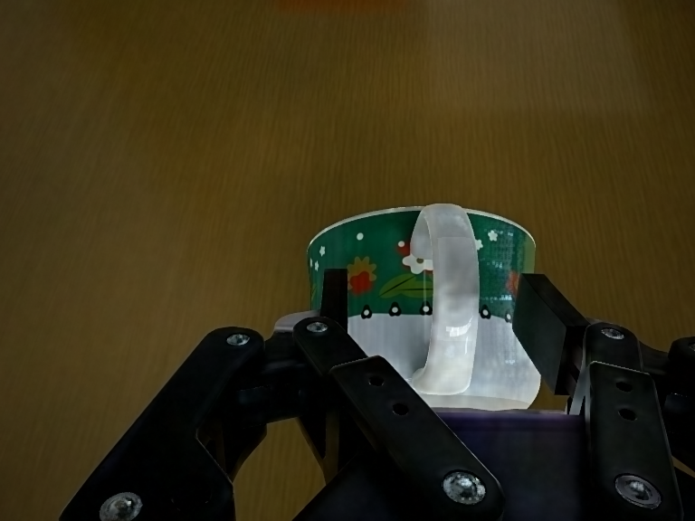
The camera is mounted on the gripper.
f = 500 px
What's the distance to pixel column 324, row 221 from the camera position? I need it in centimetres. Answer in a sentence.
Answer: The distance between the lens and pixel column 324, row 221 is 35.2 cm.
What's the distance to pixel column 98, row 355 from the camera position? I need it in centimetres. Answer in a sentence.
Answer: The distance between the lens and pixel column 98, row 355 is 30.8 cm.
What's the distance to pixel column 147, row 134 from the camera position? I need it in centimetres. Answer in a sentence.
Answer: The distance between the lens and pixel column 147, row 134 is 38.8 cm.
